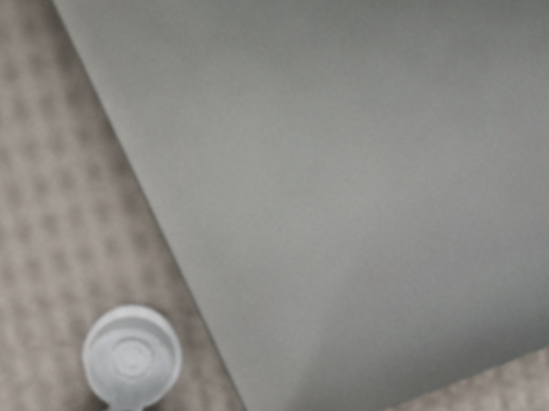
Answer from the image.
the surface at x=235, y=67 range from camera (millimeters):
333
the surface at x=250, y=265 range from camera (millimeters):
349
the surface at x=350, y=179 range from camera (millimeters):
342
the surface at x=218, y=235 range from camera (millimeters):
347
